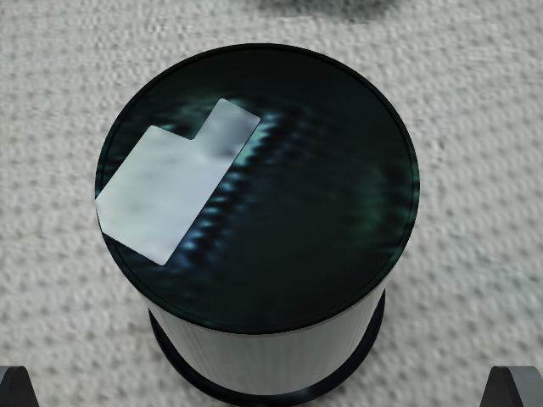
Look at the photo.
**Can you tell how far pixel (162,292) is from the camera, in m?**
0.15 metres

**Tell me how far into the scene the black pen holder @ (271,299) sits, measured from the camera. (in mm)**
149 millimetres

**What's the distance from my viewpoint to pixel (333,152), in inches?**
6 inches

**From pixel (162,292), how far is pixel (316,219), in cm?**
4 centimetres

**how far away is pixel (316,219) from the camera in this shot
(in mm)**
157 millimetres

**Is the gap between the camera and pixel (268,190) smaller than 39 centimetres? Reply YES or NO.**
YES

